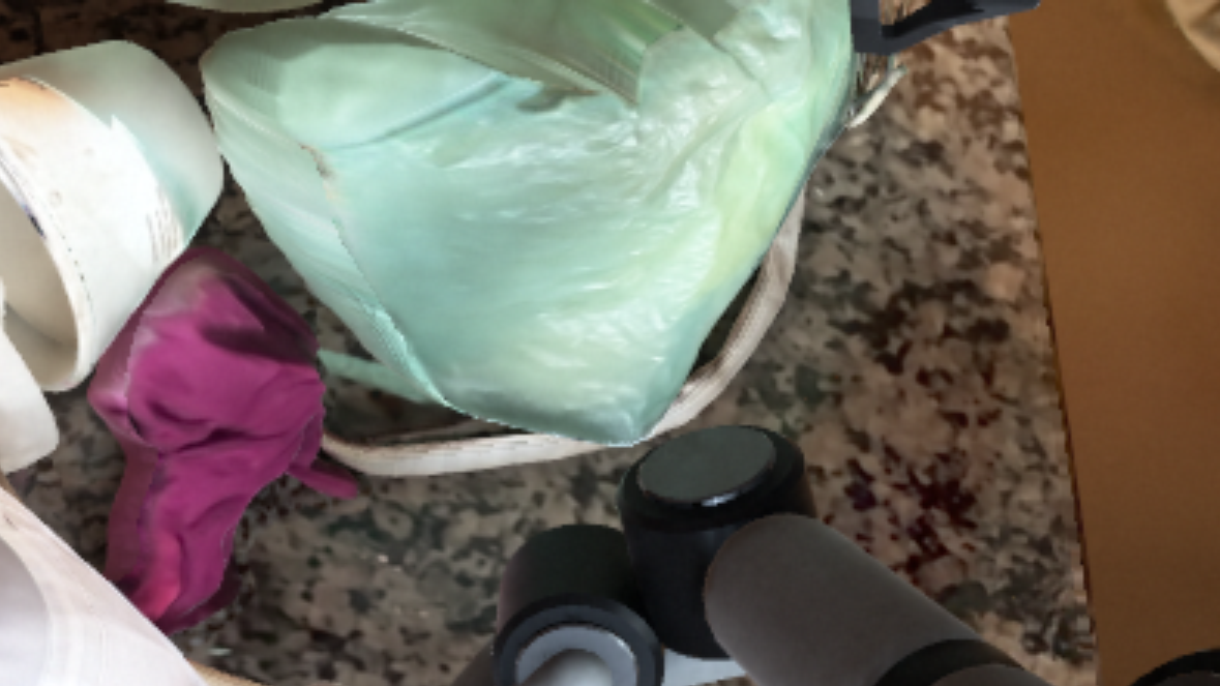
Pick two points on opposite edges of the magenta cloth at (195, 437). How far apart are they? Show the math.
Actual size ≈ 10.1 cm
Opposite edges: (112, 508), (316, 336)
Size in the image = sqrt((316 - 112)^2 + (508 - 336)^2) = 267 px
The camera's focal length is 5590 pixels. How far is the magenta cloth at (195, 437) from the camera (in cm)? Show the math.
Distance from the camera = focal length * actual size / size in the image = 5590 * 10.1 / 267 = 211.5 cm
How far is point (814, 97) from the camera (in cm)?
204.6
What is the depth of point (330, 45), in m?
1.967
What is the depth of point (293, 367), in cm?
210.2
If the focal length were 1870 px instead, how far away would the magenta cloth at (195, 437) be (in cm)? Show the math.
Distance from the camera = focal length * actual size / size in the image = 1870 * 10.1 / 267 = 70.7 cm
